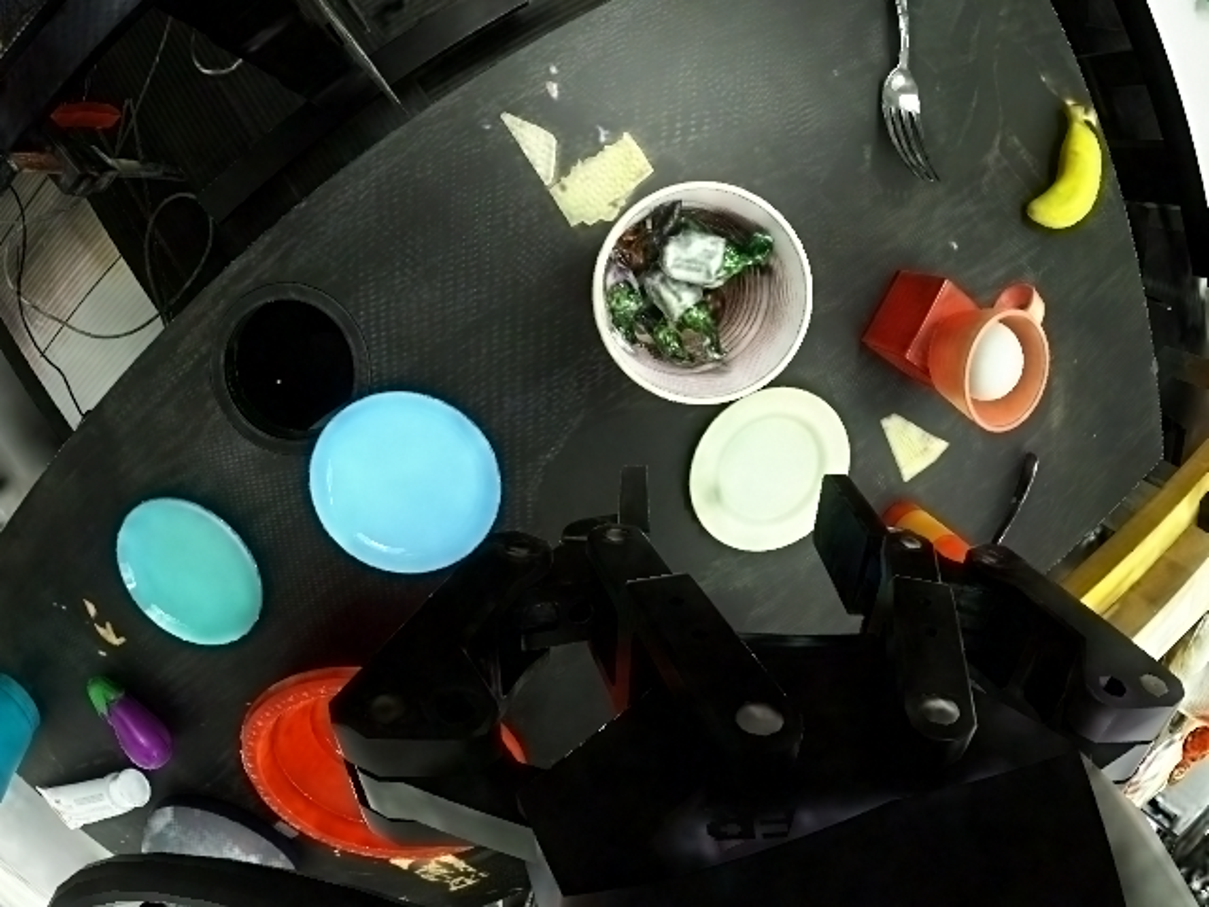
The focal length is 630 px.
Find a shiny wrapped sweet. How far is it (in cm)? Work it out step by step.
Pixel: (699, 261)
Edges: (652, 229), (746, 266)
Size in the image = sqrt((746 - 652)**2 + (266 - 229)**2) = 101 px
Real size ~ 3.8 cm
Distance from the camera = focal length * real size / size in the image = 630 * 3.8 / 101 = 23.7 cm
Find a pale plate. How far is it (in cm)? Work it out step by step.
Pixel: (741, 452)
Edges: (720, 541), (812, 394)
Size in the image = sqrt((812 - 720)**2 + (541 - 394)**2) = 173 px
Real size ~ 9.6 cm
Distance from the camera = focal length * real size / size in the image = 630 * 9.6 / 173 = 35.0 cm
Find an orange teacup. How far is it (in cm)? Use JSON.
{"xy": [953, 359], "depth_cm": 25.4}
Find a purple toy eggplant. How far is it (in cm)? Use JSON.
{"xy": [129, 726], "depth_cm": 30.9}
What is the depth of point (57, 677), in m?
0.32
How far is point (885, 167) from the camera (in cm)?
29.3
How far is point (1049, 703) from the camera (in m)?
0.10
